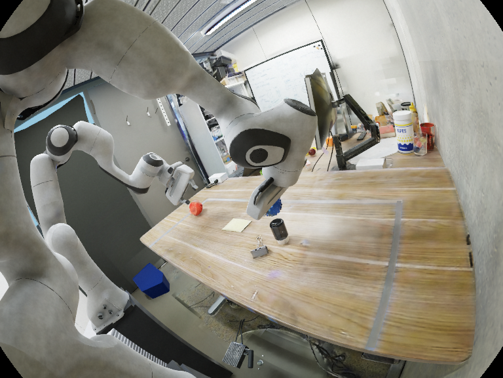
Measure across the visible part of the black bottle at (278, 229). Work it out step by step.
Real size ≈ 7.1 cm
Edges: (274, 219), (283, 239)
Size in the image = sqrt((283 - 274)^2 + (239 - 219)^2) = 22 px
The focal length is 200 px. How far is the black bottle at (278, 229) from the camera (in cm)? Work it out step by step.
Distance from the camera = focal length * real size / size in the image = 200 * 7.1 / 22 = 64.5 cm
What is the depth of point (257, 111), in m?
0.375
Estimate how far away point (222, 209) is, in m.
1.043
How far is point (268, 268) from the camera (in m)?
0.566
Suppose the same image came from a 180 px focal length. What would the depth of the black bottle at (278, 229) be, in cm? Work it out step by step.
Distance from the camera = focal length * real size / size in the image = 180 * 7.1 / 22 = 58.1 cm
